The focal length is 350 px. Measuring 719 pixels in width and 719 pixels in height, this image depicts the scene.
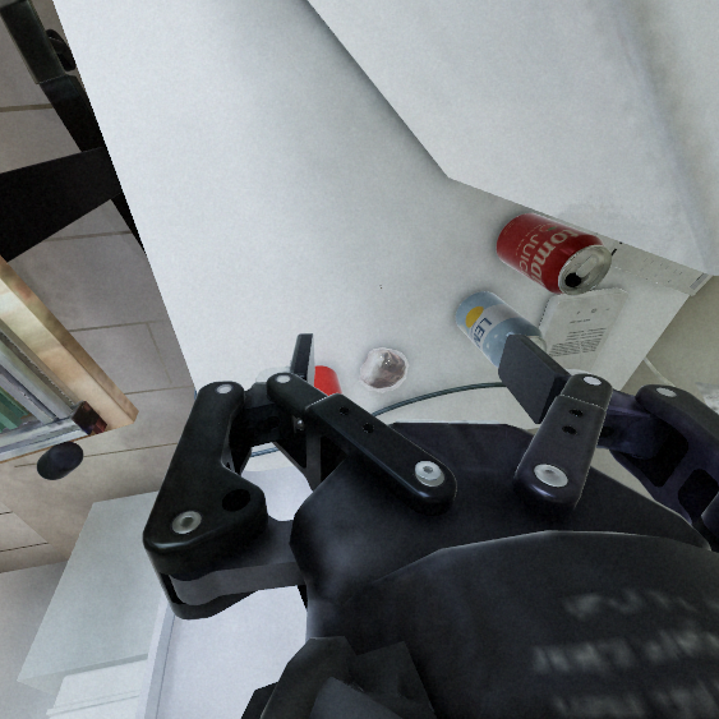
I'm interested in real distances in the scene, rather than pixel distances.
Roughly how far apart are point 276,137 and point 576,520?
40.4 centimetres

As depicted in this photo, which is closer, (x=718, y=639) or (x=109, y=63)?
(x=718, y=639)

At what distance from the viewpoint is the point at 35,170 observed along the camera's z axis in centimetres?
49.2

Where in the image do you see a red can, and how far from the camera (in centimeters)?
(549,249), 39.6 centimeters

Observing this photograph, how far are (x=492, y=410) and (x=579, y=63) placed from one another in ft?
2.011

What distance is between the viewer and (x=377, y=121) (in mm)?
371

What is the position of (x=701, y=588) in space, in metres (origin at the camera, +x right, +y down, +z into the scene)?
(0.034, 0.023, 0.039)

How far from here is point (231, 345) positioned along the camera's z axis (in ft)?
1.566

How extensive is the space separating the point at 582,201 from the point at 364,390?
416mm

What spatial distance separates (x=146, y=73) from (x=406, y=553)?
0.429 metres

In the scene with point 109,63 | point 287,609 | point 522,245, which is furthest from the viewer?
point 287,609

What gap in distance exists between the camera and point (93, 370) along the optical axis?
0.462 metres

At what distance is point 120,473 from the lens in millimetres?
1556

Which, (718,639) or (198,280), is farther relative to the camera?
(198,280)

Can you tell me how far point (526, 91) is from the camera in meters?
0.169

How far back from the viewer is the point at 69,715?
104.3 cm

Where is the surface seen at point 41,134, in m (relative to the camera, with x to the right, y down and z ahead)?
(-0.837, -0.584, 0.829)

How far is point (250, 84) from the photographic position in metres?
0.326
